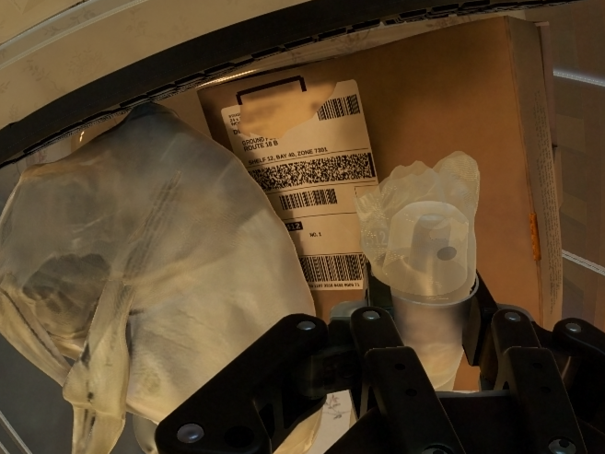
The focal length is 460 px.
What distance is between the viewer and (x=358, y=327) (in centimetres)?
11.8

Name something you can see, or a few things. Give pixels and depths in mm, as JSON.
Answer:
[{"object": "white plastic bag", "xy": [157, 209], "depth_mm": 254}, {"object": "black keyboard", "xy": [125, 92], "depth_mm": 253}, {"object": "translucent cylinder", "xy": [430, 214], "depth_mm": 138}]

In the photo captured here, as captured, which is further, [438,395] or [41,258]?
[41,258]

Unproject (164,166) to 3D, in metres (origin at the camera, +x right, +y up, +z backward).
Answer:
(-0.084, 0.037, -0.271)

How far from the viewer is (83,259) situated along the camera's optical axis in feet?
0.805

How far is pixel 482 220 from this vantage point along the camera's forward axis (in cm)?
29.1

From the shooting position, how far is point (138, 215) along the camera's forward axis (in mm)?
252

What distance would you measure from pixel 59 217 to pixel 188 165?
0.278 ft

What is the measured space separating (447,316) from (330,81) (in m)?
0.191

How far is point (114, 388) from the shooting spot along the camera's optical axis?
0.781 ft

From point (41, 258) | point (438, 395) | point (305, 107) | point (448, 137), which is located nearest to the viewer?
point (438, 395)

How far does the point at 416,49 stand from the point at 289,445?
0.290 meters

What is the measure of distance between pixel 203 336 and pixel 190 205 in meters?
0.076

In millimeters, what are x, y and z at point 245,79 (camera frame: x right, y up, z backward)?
(-39, 101, -304)

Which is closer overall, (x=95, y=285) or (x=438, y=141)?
(x=95, y=285)

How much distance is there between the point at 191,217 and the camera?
0.260m

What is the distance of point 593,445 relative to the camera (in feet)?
0.246

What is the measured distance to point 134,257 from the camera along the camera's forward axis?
9.53 inches
